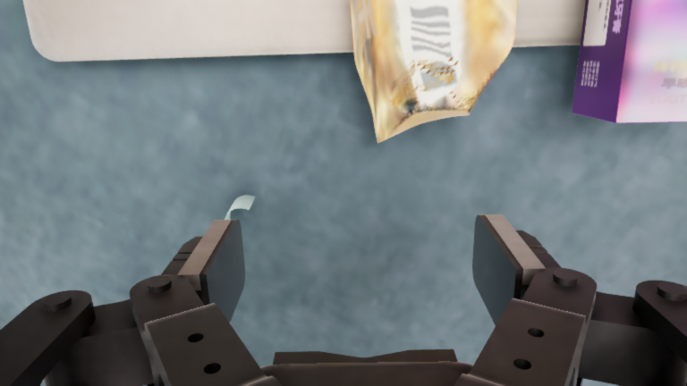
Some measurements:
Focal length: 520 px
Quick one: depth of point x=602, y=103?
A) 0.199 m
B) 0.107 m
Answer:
A)
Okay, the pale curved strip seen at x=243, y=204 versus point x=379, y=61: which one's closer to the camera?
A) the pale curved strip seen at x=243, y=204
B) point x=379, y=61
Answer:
B)
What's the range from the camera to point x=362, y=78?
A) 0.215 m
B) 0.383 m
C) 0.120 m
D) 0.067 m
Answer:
A)
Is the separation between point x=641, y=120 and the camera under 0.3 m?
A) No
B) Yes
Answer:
B)
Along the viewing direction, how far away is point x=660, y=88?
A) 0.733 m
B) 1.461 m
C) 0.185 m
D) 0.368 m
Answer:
C)
